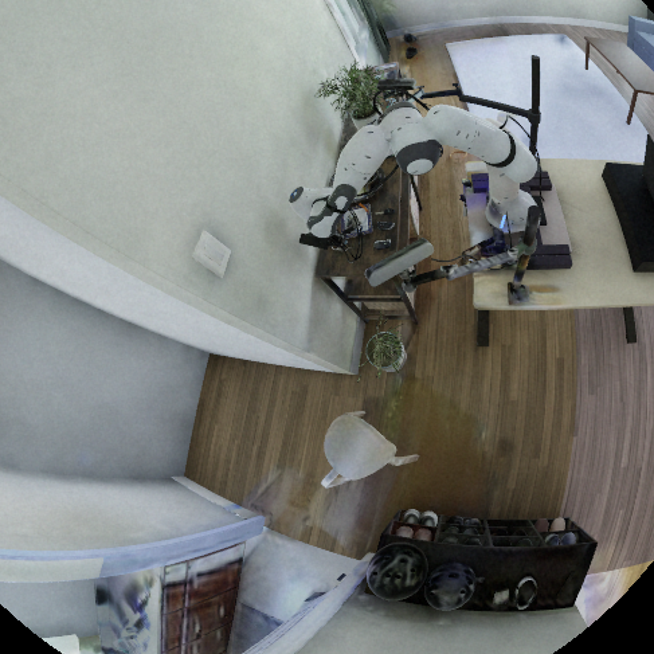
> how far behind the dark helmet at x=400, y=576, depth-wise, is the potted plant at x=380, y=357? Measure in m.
about 0.61 m
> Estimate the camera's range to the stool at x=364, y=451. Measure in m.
about 1.28 m
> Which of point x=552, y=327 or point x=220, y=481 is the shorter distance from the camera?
point x=552, y=327
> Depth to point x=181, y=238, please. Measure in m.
about 0.68 m
